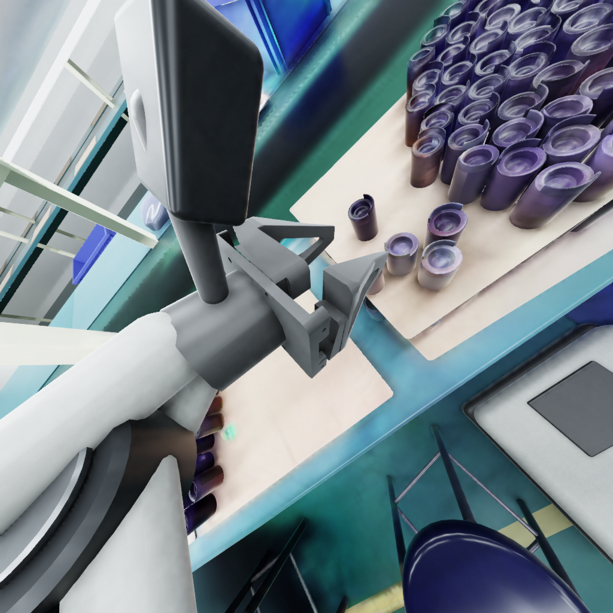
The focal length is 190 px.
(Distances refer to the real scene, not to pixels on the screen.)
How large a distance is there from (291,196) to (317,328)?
446mm

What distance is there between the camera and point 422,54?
0.783 ft

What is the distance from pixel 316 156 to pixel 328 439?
1.841ft

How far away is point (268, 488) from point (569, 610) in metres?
0.54

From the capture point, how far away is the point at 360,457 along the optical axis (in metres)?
0.86

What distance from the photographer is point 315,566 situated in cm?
83.2

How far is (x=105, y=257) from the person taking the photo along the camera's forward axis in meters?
0.89

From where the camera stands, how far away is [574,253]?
20.4cm

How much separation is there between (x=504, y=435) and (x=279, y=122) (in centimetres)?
112.3

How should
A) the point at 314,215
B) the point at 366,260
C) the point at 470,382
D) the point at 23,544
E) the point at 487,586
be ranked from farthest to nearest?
the point at 470,382, the point at 487,586, the point at 314,215, the point at 366,260, the point at 23,544

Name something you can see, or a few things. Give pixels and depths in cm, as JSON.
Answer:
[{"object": "dark purple cylinder", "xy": [478, 157], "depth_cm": 18.1}, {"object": "stool", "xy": [502, 569], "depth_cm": 34.5}]

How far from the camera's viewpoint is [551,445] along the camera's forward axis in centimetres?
51.3

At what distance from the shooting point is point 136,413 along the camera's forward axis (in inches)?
2.76

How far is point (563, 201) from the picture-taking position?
0.482 feet

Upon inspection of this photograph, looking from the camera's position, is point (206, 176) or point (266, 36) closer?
point (206, 176)

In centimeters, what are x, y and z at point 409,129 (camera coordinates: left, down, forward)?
(-13.0, -22.5, 23.9)

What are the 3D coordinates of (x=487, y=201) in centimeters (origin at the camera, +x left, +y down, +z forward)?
(-18.4, -10.7, 19.1)

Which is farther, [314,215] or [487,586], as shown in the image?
[487,586]
